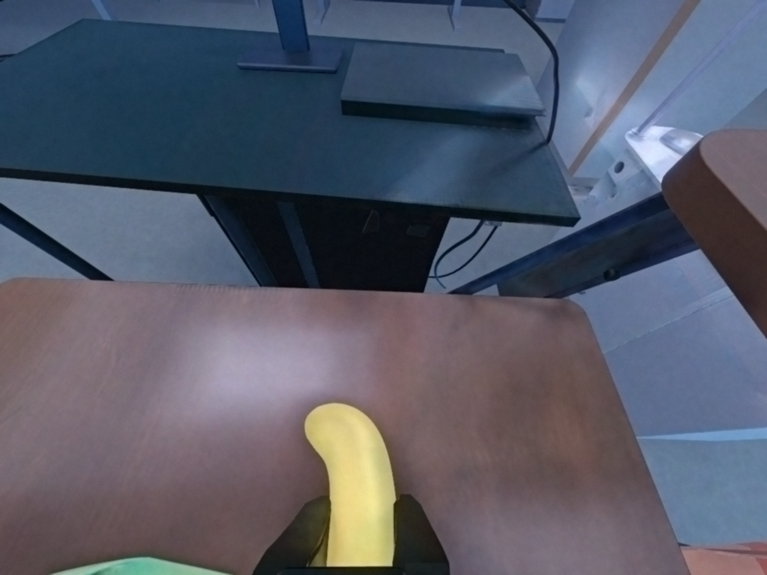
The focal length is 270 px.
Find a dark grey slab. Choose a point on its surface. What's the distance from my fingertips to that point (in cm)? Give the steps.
Where the fingertips would meet: pixel (363, 518), depth: about 11.7 cm
Dark grey slab: pixel (484, 98), depth: about 49.3 cm
Forward = object depth - fingertip depth = 49.3 - 11.7 = 37.6 cm
Right of the fingertips: about 19.0 cm
Down from the fingertips: about -43.8 cm
Straight-line distance = sqrt(forward^2 + right^2 + down^2) = sqrt(37.6^2 + 19.0^2 + (-43.8)^2) = 60.8 cm
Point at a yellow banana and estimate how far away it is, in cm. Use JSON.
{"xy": [361, 526], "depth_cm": 10.1}
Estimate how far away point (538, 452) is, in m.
0.16
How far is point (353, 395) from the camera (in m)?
0.17
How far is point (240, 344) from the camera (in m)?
0.18
